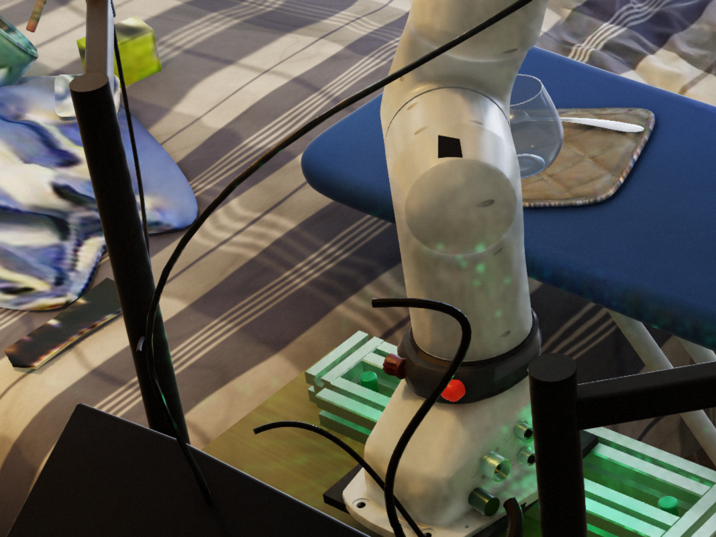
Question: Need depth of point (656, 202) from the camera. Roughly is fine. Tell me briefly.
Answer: Around 7 ft.

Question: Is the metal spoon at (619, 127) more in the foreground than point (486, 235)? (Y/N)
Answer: N

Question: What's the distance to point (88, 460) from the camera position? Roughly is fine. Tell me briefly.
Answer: Point (88, 460) sits about 6 ft away.

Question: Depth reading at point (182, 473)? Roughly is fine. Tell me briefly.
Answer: I'd say 6 ft.

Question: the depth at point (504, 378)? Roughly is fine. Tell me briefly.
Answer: 6 ft or so.

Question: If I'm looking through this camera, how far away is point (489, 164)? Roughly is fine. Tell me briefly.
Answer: 6 ft from the camera.

